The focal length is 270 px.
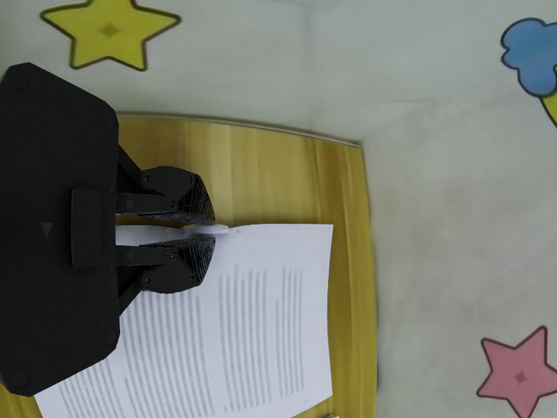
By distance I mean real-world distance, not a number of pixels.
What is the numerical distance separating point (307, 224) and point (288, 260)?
0.038m

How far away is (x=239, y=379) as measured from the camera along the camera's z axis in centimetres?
20.8

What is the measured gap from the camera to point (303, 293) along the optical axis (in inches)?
9.62

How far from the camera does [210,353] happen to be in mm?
200

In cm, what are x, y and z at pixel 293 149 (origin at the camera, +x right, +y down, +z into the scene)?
(1.7, -6.6, 29.2)

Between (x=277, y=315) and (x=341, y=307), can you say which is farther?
(x=341, y=307)

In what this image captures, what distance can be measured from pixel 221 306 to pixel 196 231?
2.65 inches

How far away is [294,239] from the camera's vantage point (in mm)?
242

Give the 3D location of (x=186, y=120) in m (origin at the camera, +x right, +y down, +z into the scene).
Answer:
(-0.088, -0.086, 0.238)

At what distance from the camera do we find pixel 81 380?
0.144m

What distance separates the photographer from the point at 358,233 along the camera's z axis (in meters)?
0.319

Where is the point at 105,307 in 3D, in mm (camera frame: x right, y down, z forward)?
(-53, 28, 65)

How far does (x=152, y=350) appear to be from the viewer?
178 millimetres

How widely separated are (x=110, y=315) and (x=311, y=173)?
0.845ft

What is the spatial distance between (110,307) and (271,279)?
0.169 metres

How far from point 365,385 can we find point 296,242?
0.763ft

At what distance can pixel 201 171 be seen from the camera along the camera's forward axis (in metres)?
0.238

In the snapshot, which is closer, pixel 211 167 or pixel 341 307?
pixel 211 167

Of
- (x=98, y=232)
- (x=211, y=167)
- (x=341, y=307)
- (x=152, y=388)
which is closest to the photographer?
(x=98, y=232)

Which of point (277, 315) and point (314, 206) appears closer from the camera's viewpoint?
point (277, 315)

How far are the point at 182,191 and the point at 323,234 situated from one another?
15.9 centimetres

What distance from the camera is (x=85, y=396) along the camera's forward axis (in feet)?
0.465

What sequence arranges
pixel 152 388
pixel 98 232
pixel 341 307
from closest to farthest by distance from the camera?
1. pixel 98 232
2. pixel 152 388
3. pixel 341 307
